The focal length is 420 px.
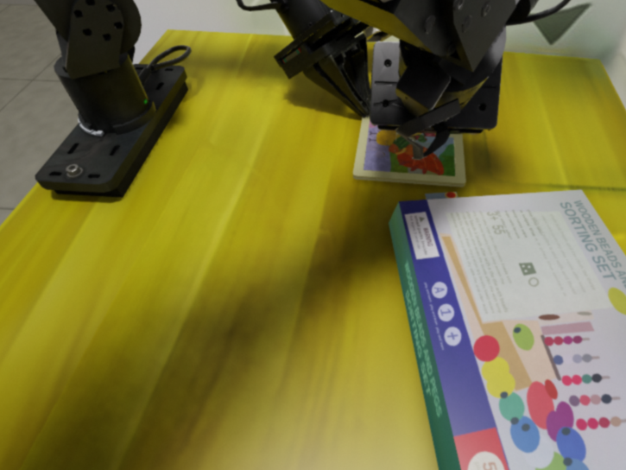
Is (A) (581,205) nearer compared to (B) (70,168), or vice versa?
(A) (581,205)

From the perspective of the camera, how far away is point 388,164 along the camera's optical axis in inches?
15.82

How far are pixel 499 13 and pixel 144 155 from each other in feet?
1.18

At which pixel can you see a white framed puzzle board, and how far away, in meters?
[441, 179], 0.383 meters

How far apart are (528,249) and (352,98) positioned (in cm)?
23.8

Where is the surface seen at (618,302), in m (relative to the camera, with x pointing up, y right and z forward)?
(-0.046, 0.208, 0.262)

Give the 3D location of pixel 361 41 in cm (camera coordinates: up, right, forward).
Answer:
(20.4, 5.2, 43.6)

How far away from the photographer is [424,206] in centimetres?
33.3

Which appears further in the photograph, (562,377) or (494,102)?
(494,102)

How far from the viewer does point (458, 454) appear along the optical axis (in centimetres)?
21.8

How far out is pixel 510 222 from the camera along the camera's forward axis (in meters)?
0.32

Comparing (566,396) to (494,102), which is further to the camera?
(494,102)

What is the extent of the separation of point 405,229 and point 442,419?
0.456 feet

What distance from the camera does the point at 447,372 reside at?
0.25 meters

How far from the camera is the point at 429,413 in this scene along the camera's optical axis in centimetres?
25.5

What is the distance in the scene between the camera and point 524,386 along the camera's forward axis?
0.773 feet

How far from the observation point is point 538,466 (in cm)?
21.0

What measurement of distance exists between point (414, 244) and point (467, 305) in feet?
0.20
